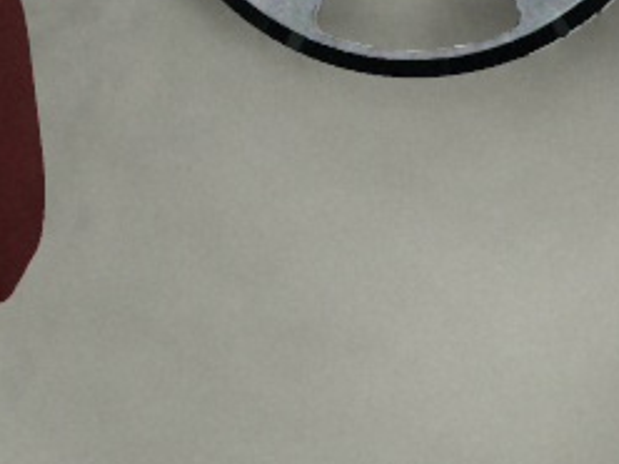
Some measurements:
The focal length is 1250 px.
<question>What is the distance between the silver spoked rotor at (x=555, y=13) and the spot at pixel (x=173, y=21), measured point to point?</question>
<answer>~7.7 cm</answer>
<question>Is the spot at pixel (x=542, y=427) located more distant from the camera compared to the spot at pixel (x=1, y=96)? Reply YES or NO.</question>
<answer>YES</answer>
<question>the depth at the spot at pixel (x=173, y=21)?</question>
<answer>~22.6 cm</answer>
